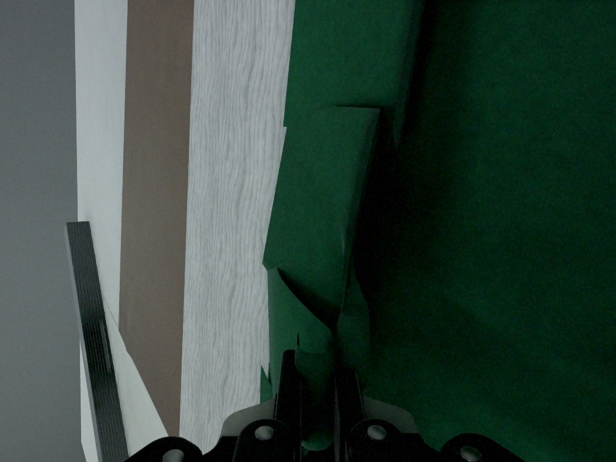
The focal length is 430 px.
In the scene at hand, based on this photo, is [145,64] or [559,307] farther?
[145,64]

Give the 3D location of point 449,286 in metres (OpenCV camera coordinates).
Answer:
(0.044, 0.017, 0.135)

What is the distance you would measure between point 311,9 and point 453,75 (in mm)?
72

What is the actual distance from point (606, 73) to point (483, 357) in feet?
0.264

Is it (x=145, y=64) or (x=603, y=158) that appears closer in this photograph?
(x=603, y=158)

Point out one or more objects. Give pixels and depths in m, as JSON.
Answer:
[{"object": "bar", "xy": [97, 378], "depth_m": 0.978}]

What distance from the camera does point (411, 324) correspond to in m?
0.149

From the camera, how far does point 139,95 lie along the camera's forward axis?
68.1 cm

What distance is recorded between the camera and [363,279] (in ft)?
0.543

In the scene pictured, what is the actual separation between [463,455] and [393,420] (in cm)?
2.2

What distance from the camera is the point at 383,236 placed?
15.6 centimetres

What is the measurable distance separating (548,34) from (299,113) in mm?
98

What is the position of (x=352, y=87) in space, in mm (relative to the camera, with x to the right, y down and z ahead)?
(15, -49, 146)

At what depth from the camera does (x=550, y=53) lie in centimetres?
10.7

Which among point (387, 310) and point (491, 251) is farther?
point (387, 310)

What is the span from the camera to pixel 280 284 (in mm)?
175

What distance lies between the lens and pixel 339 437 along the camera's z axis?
10.3 centimetres

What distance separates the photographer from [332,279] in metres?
0.152
